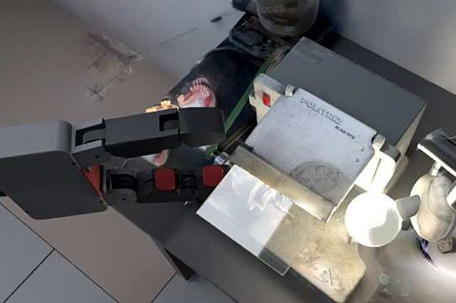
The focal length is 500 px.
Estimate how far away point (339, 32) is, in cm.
119.3
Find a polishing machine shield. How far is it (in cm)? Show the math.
Location: (289, 175)
Edges: (239, 244), (337, 108)
Span in pixels = √((337 − 239)² + (244 − 108)²) = 168 px
Physical span ≈ 24.1 cm
Depth = focal length × physical span / span in pixels = 500 × 24.1 / 168 = 71.7 cm
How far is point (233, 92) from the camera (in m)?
1.138
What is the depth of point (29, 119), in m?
1.995
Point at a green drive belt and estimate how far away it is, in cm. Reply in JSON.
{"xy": [268, 64], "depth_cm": 88.8}
